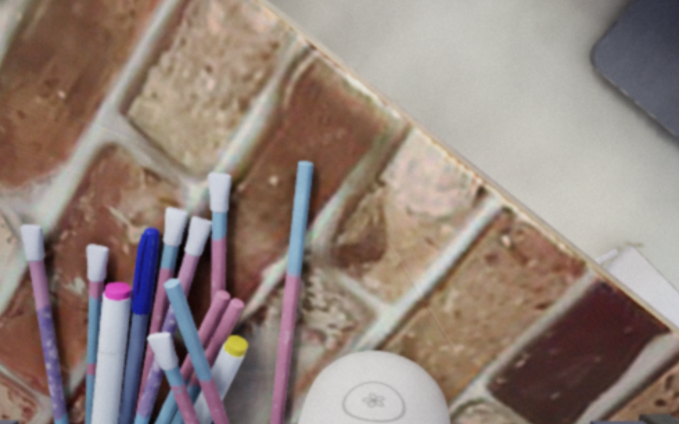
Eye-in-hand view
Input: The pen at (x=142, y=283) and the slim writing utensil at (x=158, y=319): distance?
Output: That's roughly 2.2 cm.
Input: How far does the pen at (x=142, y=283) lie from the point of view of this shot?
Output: Maybe 29.0 cm.
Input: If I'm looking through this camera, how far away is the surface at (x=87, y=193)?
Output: It's 29.0 cm away.
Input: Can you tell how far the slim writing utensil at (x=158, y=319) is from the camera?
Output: Approximately 29.8 cm.
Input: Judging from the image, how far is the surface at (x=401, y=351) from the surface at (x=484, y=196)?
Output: My estimate is 9.2 cm.
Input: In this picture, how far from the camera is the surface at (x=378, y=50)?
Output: It's 99.0 cm away.
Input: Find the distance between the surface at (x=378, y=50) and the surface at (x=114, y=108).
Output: 77.3 cm
